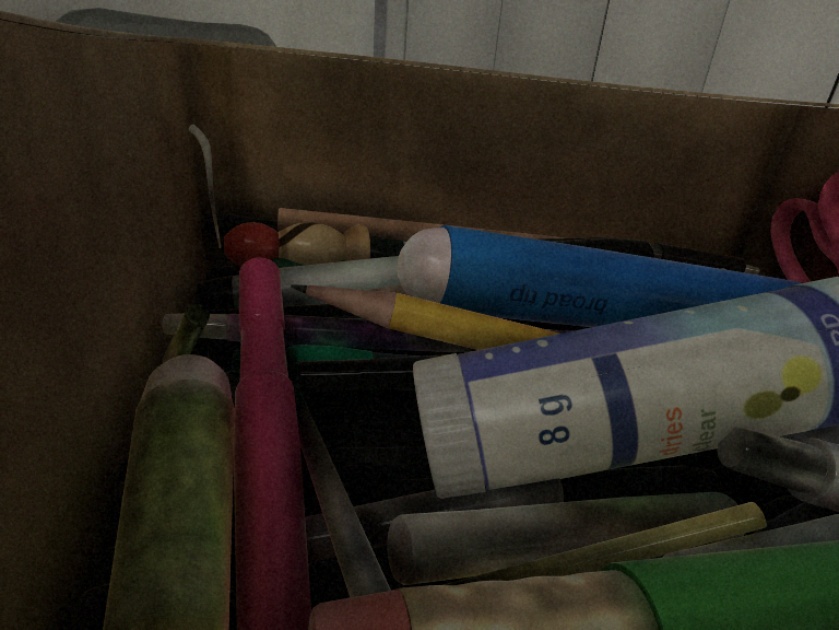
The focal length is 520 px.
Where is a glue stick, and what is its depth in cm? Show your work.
Position in the image: (540, 385)
Edges: (623, 320), (651, 461)
Size in the image = sqrt((651 - 623)**2 + (461 - 320)**2) = 144 px
True size ~ 2.2 cm
Depth = focal length * true size / size in the image = 520 * 2.2 / 144 = 7.9 cm
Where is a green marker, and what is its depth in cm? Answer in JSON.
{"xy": [172, 458], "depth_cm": 7.1}
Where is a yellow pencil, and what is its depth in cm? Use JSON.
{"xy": [482, 337], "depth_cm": 9.3}
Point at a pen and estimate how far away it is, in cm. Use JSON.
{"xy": [739, 451], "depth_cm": 7.4}
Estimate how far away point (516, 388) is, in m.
0.077
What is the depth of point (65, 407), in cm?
7.6
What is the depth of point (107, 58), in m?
0.100
